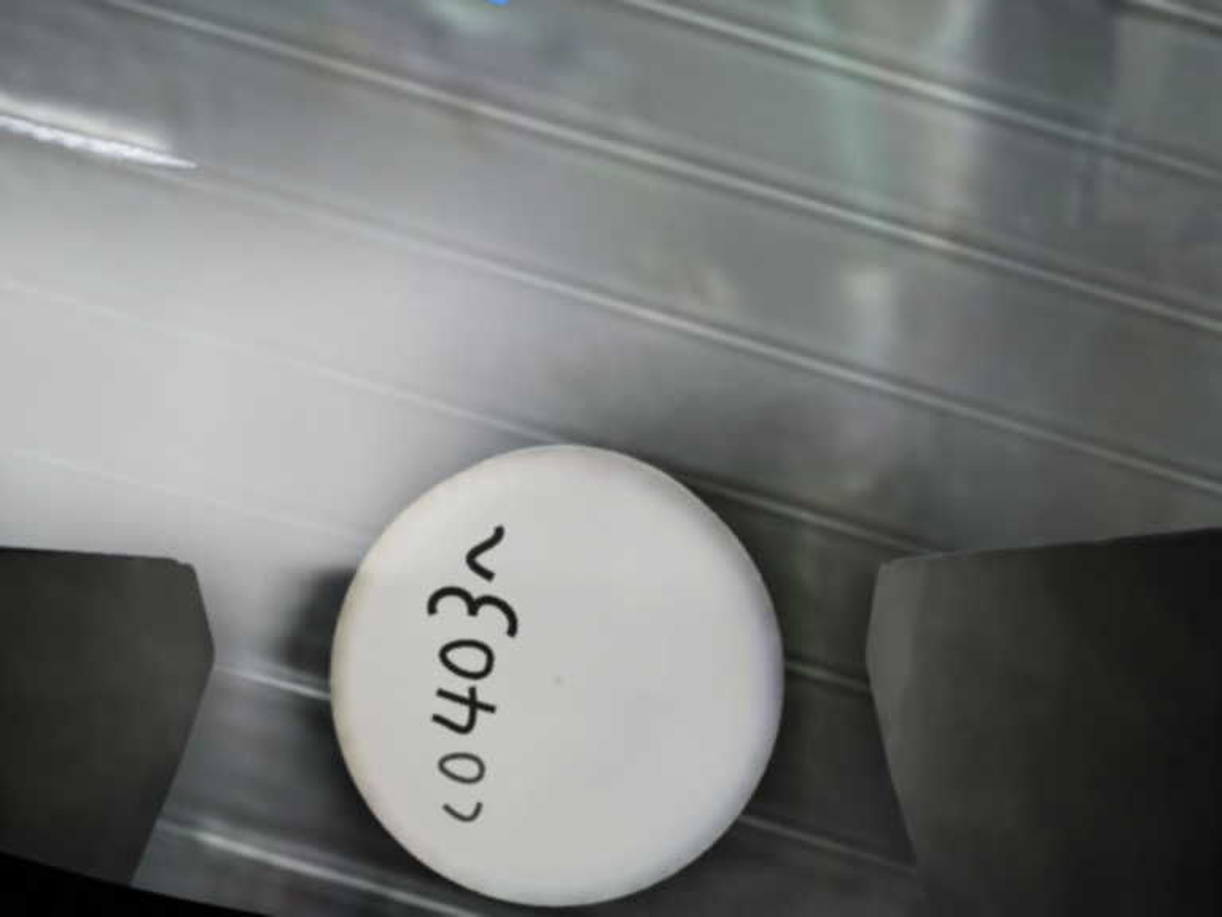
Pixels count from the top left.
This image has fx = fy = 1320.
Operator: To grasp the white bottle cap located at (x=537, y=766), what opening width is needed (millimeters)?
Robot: 38
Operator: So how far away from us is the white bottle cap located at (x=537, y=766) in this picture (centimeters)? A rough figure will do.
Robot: 11
